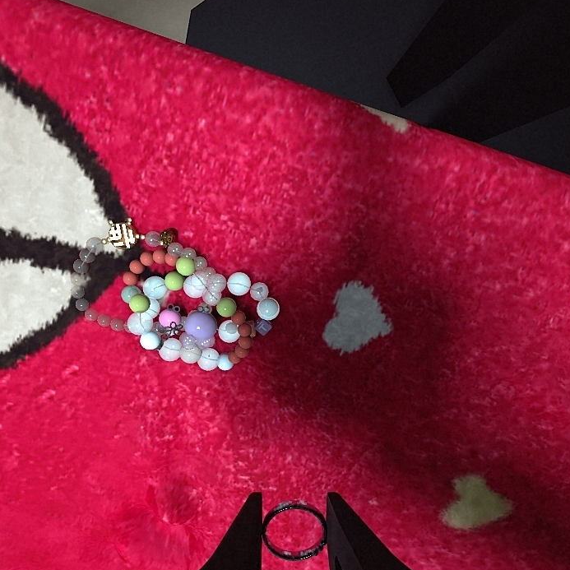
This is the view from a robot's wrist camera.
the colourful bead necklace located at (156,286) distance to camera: 140mm.
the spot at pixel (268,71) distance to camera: 535mm.
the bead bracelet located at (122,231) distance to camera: 142mm.
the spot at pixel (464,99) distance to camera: 551mm.
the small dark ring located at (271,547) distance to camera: 97mm.
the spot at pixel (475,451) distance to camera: 165mm.
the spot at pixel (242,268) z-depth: 149mm.
